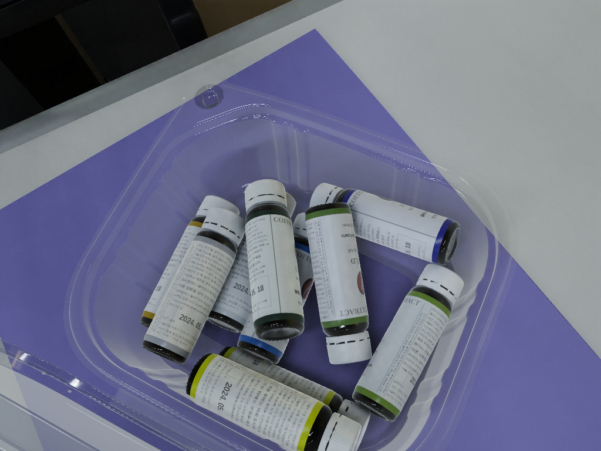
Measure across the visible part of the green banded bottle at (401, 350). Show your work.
Physical span ~ 2.3 cm
Edge pixels: (381, 339), (425, 364)
Span in the image = sqrt((425 - 381)**2 + (364 - 339)**2) = 51 px
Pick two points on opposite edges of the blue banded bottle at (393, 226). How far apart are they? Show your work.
Physical span ~ 2.3 cm
Edge pixels: (387, 247), (402, 203)
Span in the image = sqrt((402 - 387)**2 + (247 - 203)**2) = 46 px
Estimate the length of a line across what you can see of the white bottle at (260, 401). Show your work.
Physical span ~ 6.4 cm
Edge pixels: (193, 368), (323, 433)
Span in the image = sqrt((323 - 193)**2 + (433 - 368)**2) = 145 px
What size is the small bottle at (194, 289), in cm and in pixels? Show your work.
Physical span ~ 6.4 cm
Edge pixels: (162, 356), (222, 234)
Span in the image = sqrt((222 - 162)**2 + (356 - 234)**2) = 136 px
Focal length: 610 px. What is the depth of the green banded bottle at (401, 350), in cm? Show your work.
Depth = focal length * physical span / span in the image = 610 * 2.3 / 51 = 27.5 cm
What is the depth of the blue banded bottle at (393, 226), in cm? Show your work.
Depth = focal length * physical span / span in the image = 610 * 2.3 / 46 = 30.5 cm
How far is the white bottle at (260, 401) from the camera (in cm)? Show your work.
Depth = focal length * physical span / span in the image = 610 * 6.4 / 145 = 26.9 cm
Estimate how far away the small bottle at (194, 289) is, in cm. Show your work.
Depth = focal length * physical span / span in the image = 610 * 6.4 / 136 = 28.7 cm
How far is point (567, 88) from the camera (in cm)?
36.3
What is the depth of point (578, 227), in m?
0.327
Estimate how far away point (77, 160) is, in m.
0.387
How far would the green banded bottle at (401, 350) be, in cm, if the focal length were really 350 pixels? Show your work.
Depth = focal length * physical span / span in the image = 350 * 2.3 / 51 = 15.8 cm
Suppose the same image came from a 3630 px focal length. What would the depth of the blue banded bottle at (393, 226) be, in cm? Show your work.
Depth = focal length * physical span / span in the image = 3630 * 2.3 / 46 = 181.5 cm
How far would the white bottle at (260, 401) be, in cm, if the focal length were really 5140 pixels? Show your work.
Depth = focal length * physical span / span in the image = 5140 * 6.4 / 145 = 226.9 cm
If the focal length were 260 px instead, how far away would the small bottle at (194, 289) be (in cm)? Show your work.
Depth = focal length * physical span / span in the image = 260 * 6.4 / 136 = 12.2 cm
